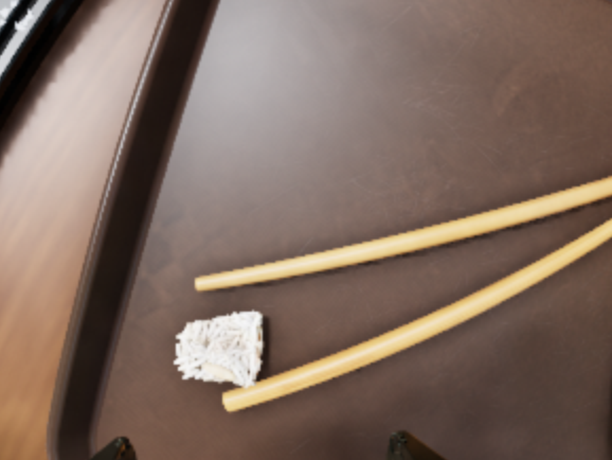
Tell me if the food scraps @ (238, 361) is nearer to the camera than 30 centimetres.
yes

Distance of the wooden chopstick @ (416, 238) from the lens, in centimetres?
17.0 centimetres

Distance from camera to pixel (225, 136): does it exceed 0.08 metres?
yes

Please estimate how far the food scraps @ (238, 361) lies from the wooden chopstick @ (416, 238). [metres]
0.075 metres

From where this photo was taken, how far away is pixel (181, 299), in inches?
6.6 inches

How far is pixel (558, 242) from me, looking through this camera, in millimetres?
184 millimetres

